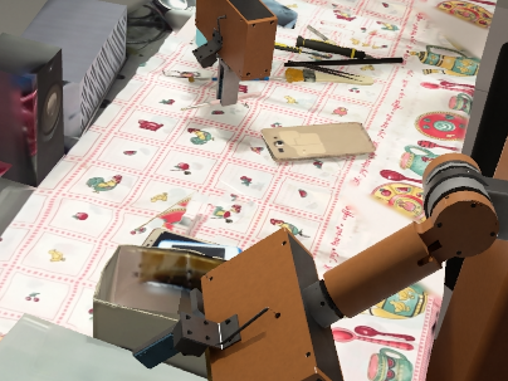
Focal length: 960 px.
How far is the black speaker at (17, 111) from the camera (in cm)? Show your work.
Physical size ≈ 19.1 cm
Endpoints: (15, 36), (19, 182)
Size in the image = √((19 - 15)² + (182 - 36)²) = 146 px
Distance = focal length × physical size / size in the image = 960 × 19.1 / 146 = 125.6 cm
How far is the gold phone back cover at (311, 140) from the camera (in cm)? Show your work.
Physical size ≈ 15.5 cm
Endpoints: (268, 144), (369, 136)
Size in the image = √((369 - 268)² + (144 - 136)²) = 101 px
Distance = focal length × physical size / size in the image = 960 × 15.5 / 101 = 147.3 cm
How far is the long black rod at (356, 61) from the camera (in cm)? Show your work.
Physical size ≈ 16.9 cm
Endpoints: (305, 64), (403, 60)
Size in the image = √((403 - 305)² + (64 - 60)²) = 98 px
Distance = focal length × physical size / size in the image = 960 × 16.9 / 98 = 165.6 cm
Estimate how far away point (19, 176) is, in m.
1.29
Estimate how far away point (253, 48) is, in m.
1.26
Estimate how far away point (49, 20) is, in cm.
144.1
